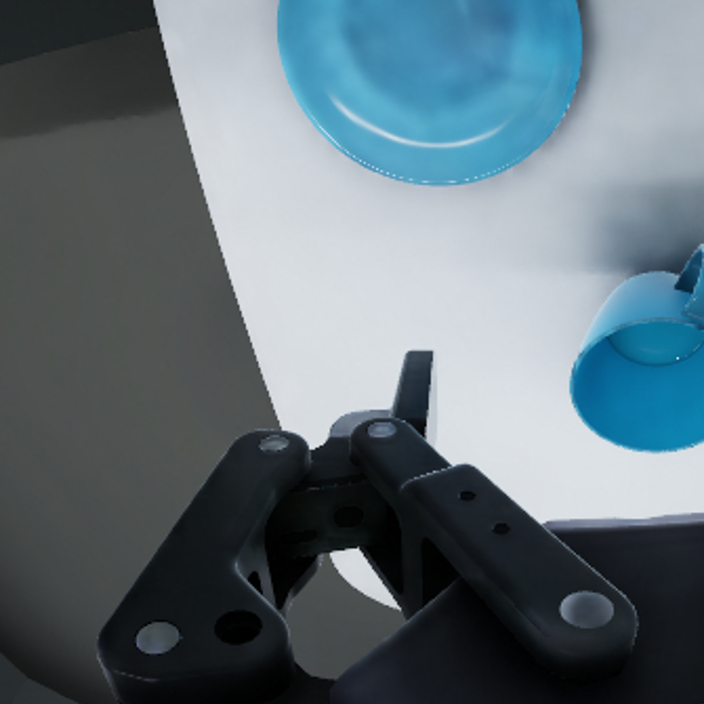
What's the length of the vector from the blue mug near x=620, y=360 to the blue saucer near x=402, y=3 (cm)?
roughly 15.0 cm

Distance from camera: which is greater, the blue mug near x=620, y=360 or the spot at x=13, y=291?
The spot at x=13, y=291 sits farther back.

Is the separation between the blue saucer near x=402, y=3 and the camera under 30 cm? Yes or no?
yes

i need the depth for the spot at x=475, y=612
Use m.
Roughly 0.080 m.

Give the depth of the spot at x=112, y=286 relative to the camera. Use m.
That's 1.481 m.

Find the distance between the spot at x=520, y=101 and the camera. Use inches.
I'd estimate 7.8 in.

